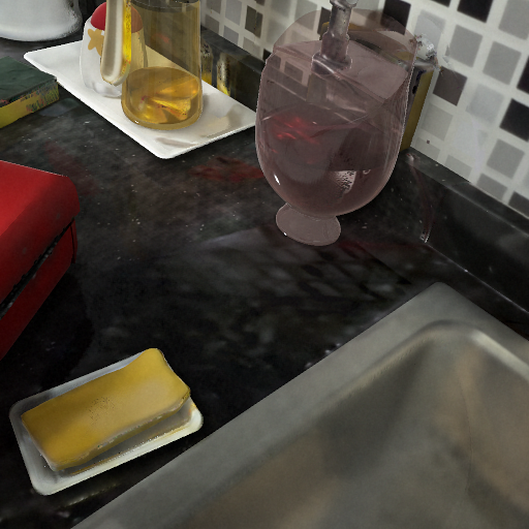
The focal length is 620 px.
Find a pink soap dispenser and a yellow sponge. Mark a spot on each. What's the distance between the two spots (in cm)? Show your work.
Pink soap dispenser: pixel (312, 167), depth ≈ 46.1 cm
Yellow sponge: pixel (112, 408), depth ≈ 36.0 cm
Offset in the image plane ≈ 19.8 cm
Depth offset = 46.1 - 36.0 = 10.1 cm
Straight-line distance = √(offset in the image plane² + depth offset²) = √(19.8² + 10.1²) = 22.2 cm
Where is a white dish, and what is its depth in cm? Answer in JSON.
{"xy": [37, 464], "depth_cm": 33.9}
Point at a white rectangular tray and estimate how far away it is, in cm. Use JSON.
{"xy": [159, 143], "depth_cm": 59.3}
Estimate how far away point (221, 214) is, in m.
0.528
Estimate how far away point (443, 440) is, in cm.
50.0
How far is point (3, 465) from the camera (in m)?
0.341
